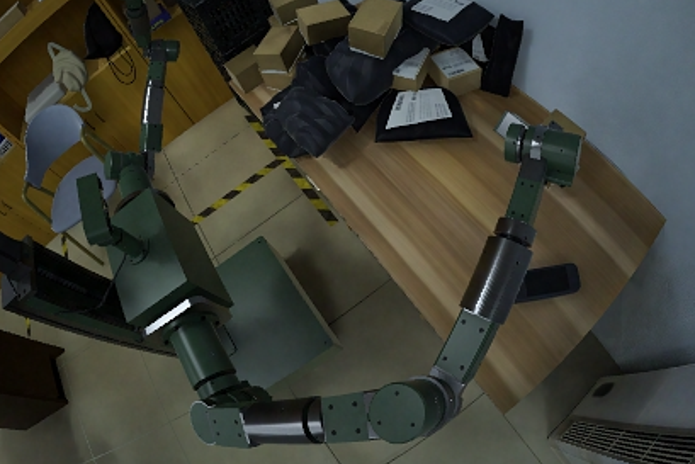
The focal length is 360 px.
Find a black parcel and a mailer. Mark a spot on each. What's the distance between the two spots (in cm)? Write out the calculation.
Black parcel: pixel (306, 121), depth: about 79.2 cm
Mailer: pixel (454, 22), depth: about 70.6 cm
Gap in the image plane: about 41.3 cm
Depth gap = 79.2 - 70.6 = 8.6 cm
Total distance = sqrt(gap in the image plane^2 + depth gap^2) = sqrt(41.3^2 + 8.6^2) = 42.2 cm
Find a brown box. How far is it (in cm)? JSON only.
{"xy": [376, 22], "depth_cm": 72.5}
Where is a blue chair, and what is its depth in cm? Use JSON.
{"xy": [60, 123], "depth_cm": 154.7}
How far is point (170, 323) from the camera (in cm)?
62.0
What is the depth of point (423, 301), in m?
0.63
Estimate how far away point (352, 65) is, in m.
0.80
